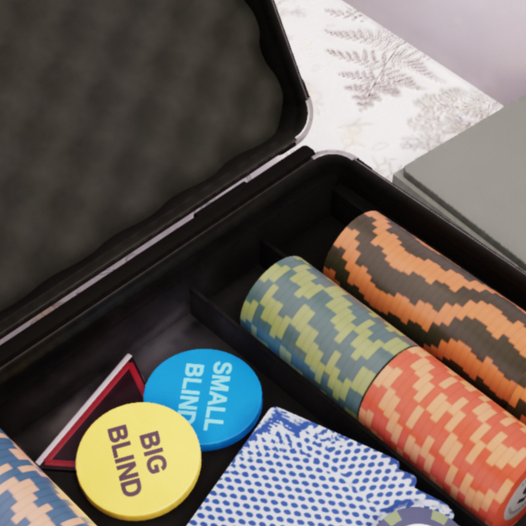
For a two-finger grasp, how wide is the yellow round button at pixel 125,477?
1.9 in

